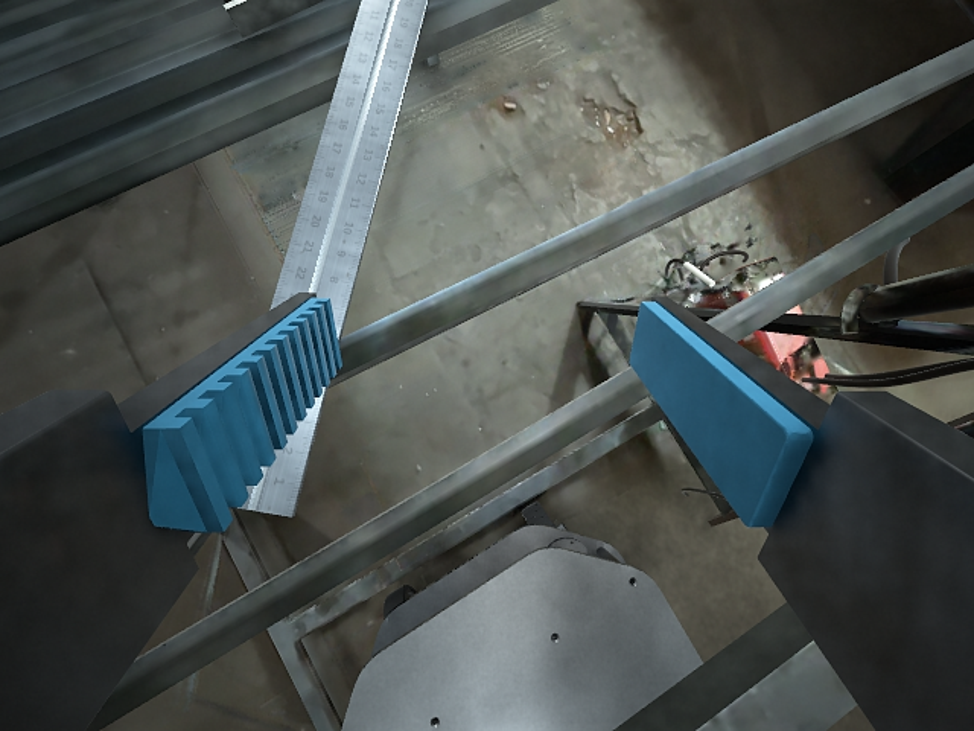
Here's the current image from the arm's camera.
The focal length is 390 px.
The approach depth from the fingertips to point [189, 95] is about 11cm.
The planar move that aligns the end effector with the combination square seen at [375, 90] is 4cm to the left and 6cm up.
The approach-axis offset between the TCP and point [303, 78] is 11cm.
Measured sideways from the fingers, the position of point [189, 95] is 12cm to the left.
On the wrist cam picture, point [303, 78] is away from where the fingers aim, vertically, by 6cm up.
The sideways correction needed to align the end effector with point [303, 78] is 7cm to the left.
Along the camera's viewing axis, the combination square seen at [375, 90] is 15cm out.
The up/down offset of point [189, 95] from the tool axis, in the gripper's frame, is 6cm up.
